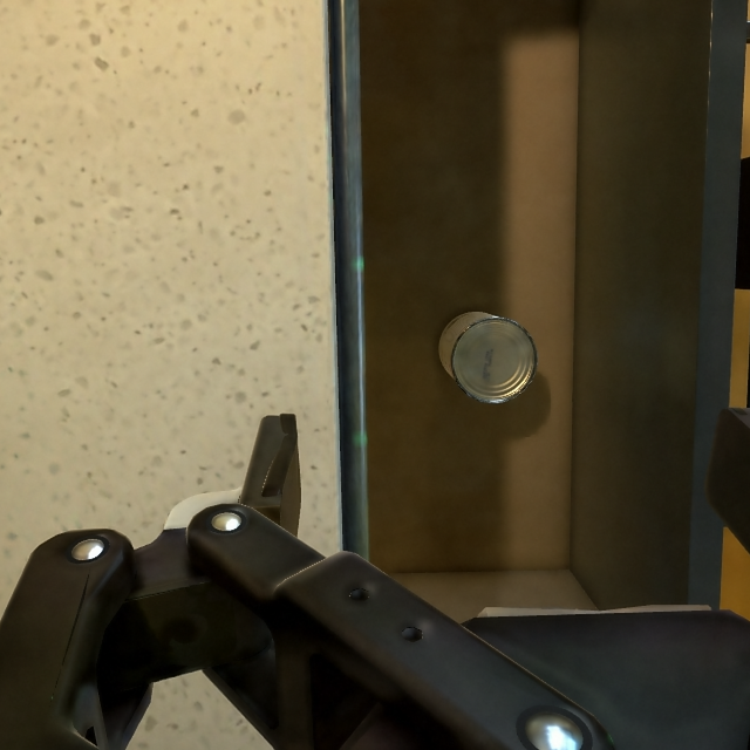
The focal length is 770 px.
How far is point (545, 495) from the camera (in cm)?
79.6
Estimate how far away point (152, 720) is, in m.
0.30
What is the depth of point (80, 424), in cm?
28.2
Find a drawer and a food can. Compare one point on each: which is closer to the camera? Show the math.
Drawer: pixel (352, 325), depth ~ 35.3 cm
Food can: pixel (486, 375), depth ~ 66.9 cm
Depths: 35.3 < 66.9
Closer to the camera: drawer
